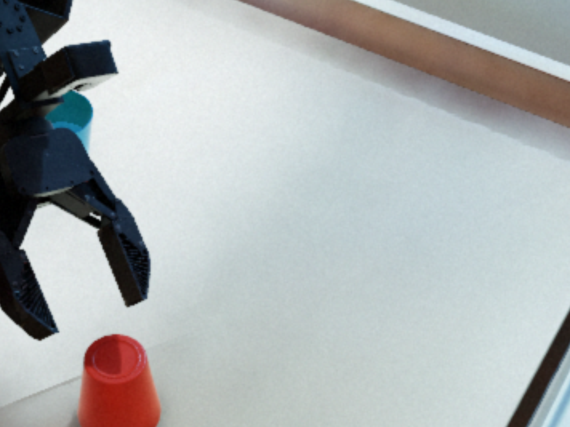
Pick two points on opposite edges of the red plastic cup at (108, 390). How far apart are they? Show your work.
Actual size ≈ 6.6 cm
Edge pixels: (80, 390), (156, 390)
Size in the image = 156 − 80 = 76 px
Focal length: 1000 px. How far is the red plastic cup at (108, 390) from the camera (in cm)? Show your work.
Distance = focal length × actual size / size in the image = 1000 × 6.6 / 76 = 86.8 cm
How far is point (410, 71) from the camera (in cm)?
122.4
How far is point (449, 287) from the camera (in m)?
1.011
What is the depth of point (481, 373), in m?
0.946
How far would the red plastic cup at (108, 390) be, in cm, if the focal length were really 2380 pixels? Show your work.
Distance = focal length × actual size / size in the image = 2380 × 6.6 / 76 = 206.7 cm
